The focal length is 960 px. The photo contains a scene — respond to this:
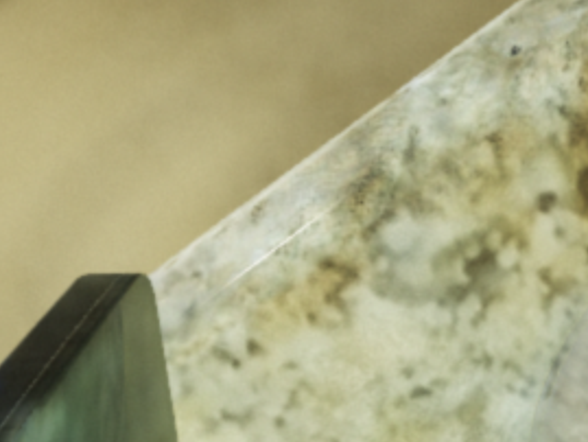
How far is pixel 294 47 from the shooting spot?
0.340 metres

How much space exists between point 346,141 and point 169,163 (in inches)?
5.37

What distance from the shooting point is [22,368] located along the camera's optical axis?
0.072 m

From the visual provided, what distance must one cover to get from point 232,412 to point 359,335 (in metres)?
0.032

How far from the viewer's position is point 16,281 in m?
0.343

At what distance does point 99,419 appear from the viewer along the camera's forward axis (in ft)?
0.252

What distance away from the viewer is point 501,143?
0.209m

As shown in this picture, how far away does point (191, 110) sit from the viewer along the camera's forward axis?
0.340 meters

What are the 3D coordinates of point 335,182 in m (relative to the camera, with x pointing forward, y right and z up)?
(0.210, 0.009, 0.008)

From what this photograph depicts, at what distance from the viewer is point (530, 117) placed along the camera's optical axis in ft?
0.687

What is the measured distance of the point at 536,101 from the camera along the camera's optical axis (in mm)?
209

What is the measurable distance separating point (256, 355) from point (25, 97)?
163mm

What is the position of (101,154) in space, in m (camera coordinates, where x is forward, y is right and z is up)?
(0.340, -0.063, 0.022)

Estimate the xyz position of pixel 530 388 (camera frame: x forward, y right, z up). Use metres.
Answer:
(0.217, 0.055, -0.039)

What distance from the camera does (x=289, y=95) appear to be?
34.2 centimetres
